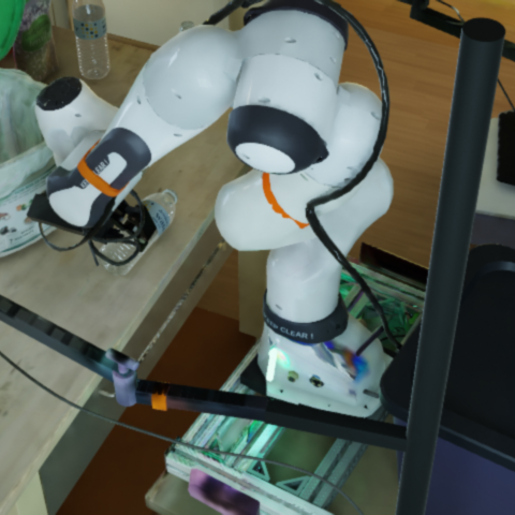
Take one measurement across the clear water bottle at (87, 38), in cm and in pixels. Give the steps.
Physical size ≈ 5.8 cm
Edges: (76, 40), (107, 37)
Size in the image = √((107 - 76)² + (40 - 37)²) = 31 px
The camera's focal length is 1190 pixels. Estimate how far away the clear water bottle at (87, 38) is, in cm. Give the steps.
Distance = focal length · physical size / size in the image = 1190 · 5.8 / 31 = 222.6 cm
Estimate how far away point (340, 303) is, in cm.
179.0
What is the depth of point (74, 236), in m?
1.993
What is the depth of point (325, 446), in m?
1.839
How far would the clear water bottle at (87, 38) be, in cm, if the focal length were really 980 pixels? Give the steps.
Distance = focal length · physical size / size in the image = 980 · 5.8 / 31 = 183.4 cm
